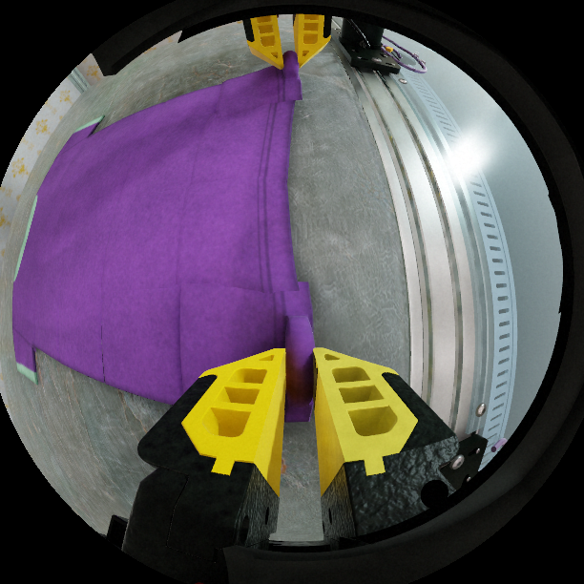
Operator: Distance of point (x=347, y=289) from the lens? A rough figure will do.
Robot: 5 in.
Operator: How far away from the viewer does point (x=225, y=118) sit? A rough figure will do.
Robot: 5 in.
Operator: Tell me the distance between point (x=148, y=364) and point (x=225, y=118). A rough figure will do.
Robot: 8 in.
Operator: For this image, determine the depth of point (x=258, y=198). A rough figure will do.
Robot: 5 in.
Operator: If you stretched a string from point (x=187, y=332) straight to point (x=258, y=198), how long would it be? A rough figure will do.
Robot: 4 in.
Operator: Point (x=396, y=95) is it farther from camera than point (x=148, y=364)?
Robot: Yes.
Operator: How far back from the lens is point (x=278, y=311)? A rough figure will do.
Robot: 4 in.
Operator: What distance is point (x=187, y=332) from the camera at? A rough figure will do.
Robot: 4 in.
